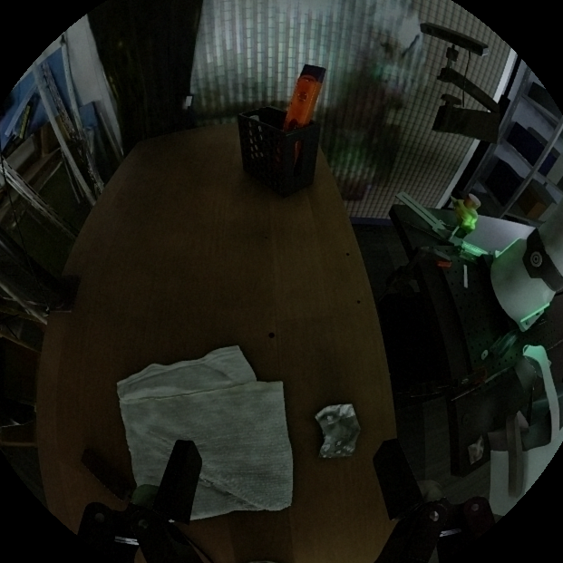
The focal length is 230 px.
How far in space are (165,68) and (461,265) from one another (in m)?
1.064

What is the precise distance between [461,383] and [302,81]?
1.739ft

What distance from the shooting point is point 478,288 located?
0.341 meters

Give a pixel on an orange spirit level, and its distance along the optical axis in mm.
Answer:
(303,111), 295 mm

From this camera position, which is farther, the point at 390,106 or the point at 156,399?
the point at 390,106

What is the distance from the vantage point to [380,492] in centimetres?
17.6

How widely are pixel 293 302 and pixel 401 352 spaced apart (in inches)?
12.00

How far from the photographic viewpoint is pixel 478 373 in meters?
0.242

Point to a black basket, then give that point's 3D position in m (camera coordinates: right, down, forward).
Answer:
(273, 121), at (-0.016, -0.319, 0.373)

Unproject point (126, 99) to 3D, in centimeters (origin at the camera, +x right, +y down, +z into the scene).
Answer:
(-58.9, -69.1, 50.8)

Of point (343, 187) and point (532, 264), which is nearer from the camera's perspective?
point (532, 264)

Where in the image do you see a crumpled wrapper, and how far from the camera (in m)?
(333,424), 0.223 m

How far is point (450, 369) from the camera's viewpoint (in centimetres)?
28.4

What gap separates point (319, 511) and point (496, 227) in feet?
2.698

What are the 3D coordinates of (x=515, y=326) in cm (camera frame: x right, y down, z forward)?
(44.9, 8.9, 25.9)

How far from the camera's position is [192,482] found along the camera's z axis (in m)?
0.066

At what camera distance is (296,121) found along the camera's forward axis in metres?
0.316

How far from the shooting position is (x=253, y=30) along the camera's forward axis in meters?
0.425

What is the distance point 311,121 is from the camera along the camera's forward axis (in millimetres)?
314

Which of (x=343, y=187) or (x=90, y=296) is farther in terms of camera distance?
(x=343, y=187)
